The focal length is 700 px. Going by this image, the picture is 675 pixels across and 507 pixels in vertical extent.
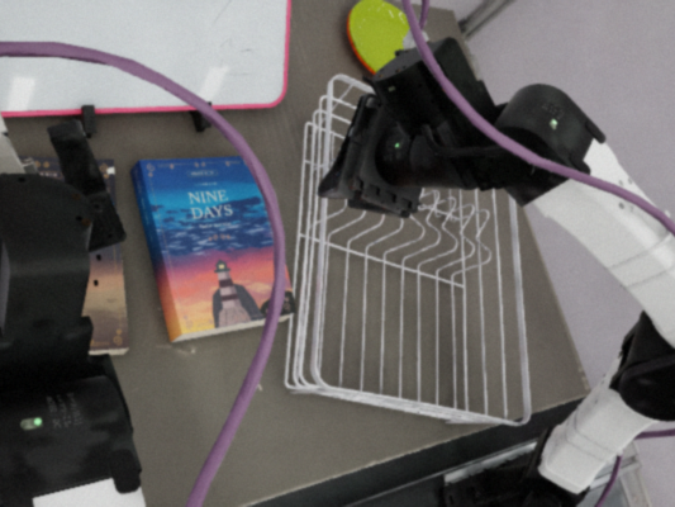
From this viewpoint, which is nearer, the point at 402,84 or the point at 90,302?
the point at 402,84

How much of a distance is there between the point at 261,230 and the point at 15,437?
0.535m

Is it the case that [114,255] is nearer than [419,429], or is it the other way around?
[114,255]

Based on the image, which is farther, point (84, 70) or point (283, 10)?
point (283, 10)

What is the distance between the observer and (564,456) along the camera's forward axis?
76.5 cm

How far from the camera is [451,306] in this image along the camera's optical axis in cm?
101.2

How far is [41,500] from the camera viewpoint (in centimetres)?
31.0

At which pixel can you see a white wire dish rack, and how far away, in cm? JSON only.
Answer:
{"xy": [353, 397], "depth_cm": 80.3}

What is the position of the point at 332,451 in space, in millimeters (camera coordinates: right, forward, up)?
(-6, 828, -233)

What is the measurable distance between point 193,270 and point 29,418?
45.7 cm

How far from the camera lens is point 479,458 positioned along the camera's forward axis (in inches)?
38.32

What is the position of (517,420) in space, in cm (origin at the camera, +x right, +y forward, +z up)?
(26.5, 103.6, -24.6)

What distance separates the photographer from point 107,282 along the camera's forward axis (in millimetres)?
726

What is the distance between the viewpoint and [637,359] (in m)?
0.615

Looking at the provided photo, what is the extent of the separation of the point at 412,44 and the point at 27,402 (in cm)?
47.2

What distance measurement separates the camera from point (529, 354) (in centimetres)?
106.5

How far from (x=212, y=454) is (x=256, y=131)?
2.159ft

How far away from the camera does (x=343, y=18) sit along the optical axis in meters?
1.100
